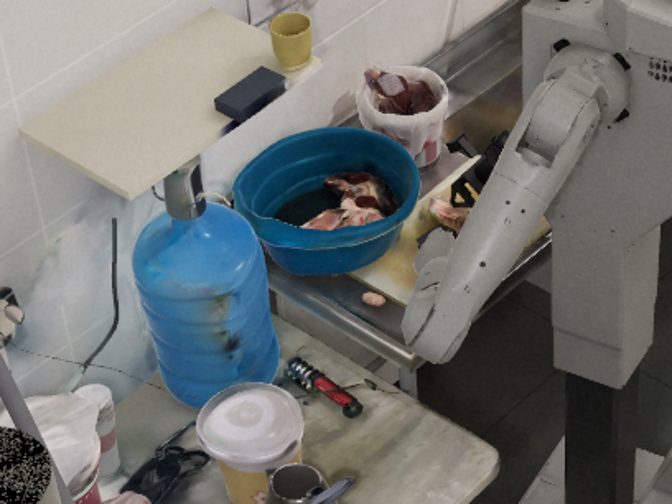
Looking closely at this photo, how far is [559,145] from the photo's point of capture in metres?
3.208

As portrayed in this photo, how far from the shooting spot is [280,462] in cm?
357.0

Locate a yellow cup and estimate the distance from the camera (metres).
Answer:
(290,53), 3.573 metres

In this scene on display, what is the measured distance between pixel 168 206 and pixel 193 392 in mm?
432

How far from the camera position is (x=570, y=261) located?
3634mm

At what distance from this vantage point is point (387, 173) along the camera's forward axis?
13.546ft

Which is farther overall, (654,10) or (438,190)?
(438,190)

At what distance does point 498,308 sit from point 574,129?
6.594 ft

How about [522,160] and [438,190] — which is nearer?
[522,160]

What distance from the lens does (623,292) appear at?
3617 mm

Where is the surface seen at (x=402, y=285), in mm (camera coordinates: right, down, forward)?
(142, 72, 3950)

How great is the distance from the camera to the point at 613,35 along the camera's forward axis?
321.8cm

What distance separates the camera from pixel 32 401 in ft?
11.929

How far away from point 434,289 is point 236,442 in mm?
516

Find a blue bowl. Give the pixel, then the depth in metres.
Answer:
[290, 165], 4.161 metres

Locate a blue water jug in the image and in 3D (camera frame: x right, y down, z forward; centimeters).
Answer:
(203, 282), at (-26.1, 6.0, 364.8)

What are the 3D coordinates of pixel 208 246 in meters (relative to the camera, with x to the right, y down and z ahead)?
(-0.254, -0.011, 3.684)

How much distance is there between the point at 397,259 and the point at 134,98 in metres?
0.754

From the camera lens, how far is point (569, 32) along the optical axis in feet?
10.779

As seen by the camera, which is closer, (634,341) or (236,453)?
(236,453)
